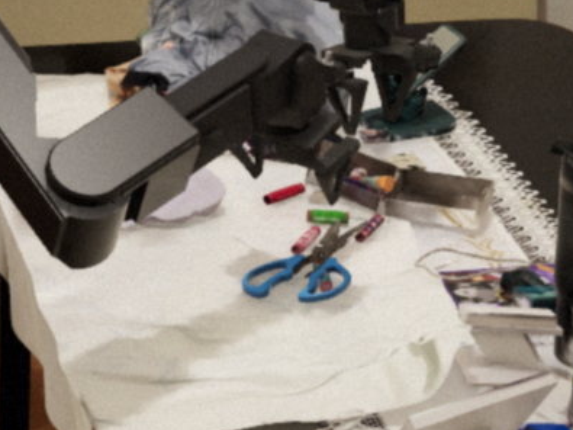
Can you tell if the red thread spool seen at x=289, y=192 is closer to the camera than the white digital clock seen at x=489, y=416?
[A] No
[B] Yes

[A]

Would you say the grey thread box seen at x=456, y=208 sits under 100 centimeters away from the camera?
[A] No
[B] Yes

[A]

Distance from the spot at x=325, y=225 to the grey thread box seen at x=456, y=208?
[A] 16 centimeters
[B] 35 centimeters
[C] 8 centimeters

[A]

